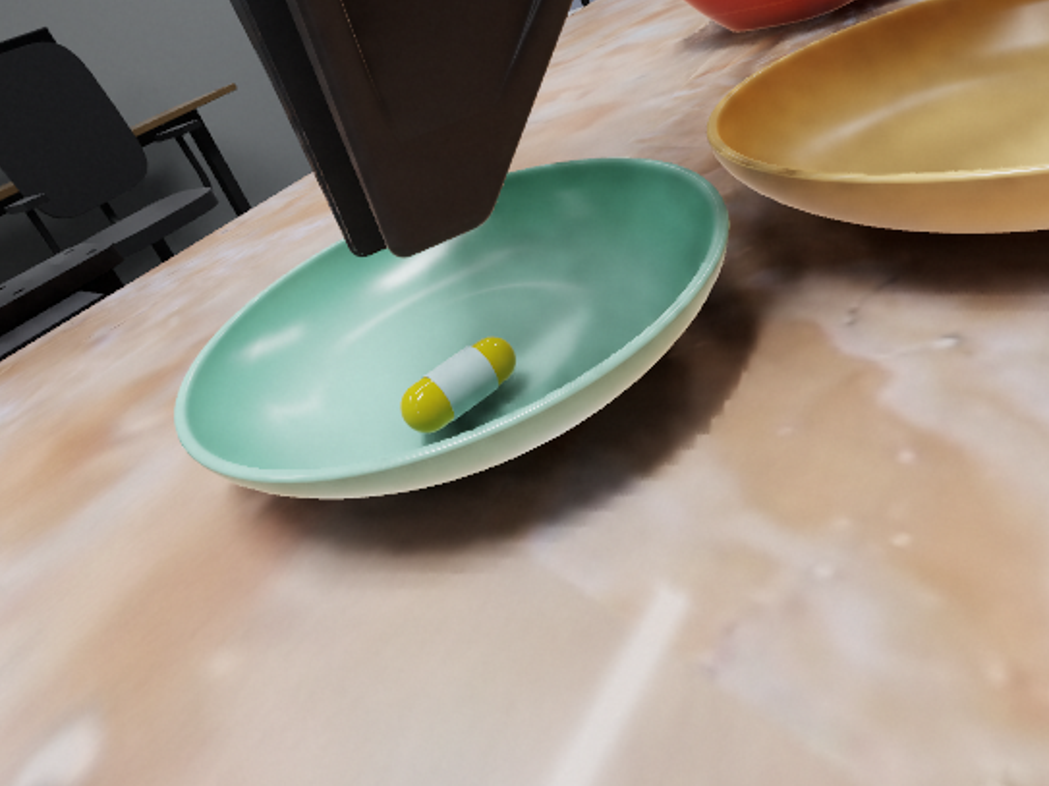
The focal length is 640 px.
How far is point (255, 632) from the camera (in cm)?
8.8
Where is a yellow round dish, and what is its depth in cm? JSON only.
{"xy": [951, 99], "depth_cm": 13.5}
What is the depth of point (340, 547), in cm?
9.6
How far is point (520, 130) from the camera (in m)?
0.071
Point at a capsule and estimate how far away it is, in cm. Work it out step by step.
Pixel: (458, 375)
Opposite edges: (405, 421), (511, 346)
Size in the image = √((511 - 405)² + (421 - 346)²) = 130 px
Actual size ≈ 2.1 cm
Depth = focal length × actual size / size in the image = 640 × 2.1 / 130 = 10.3 cm
